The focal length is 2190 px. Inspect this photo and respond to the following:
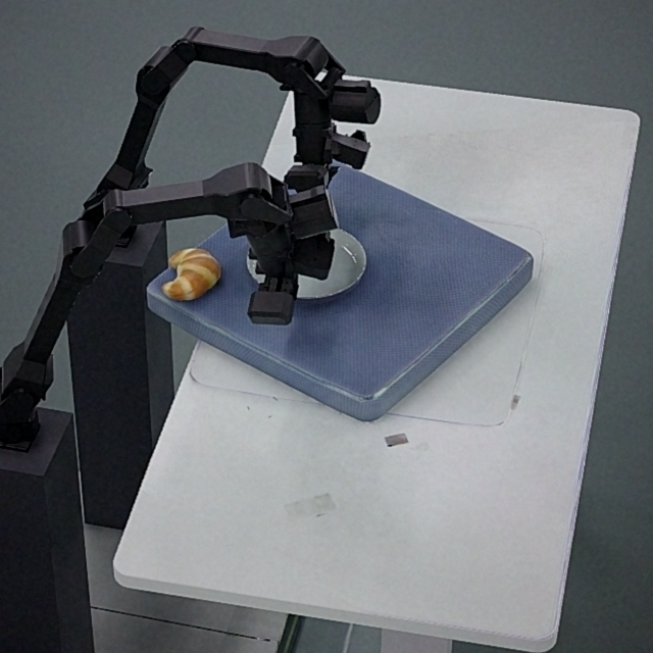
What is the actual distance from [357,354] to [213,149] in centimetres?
188.8

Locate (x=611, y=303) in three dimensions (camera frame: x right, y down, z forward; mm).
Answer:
(598, -48, 4601)

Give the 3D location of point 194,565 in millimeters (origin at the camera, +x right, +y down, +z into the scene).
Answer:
(-177, 321, 2941)

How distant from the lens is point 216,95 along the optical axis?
203.14 inches

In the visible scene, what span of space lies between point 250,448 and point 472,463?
0.316 m

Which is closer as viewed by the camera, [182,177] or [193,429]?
[193,429]

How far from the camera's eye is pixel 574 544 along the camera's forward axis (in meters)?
4.076

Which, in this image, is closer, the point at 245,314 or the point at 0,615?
the point at 245,314

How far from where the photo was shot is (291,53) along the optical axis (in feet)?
10.639

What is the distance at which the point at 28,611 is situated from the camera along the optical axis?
3.441 metres

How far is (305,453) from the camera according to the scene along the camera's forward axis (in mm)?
3106

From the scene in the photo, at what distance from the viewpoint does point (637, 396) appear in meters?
4.385

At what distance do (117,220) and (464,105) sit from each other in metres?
0.933

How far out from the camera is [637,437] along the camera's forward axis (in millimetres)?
4296

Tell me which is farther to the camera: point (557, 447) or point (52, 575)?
point (52, 575)

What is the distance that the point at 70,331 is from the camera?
3730 mm

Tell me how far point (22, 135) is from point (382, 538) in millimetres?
2307

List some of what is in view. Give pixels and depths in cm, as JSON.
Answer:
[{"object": "bread", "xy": [189, 261], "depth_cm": 328.9}]
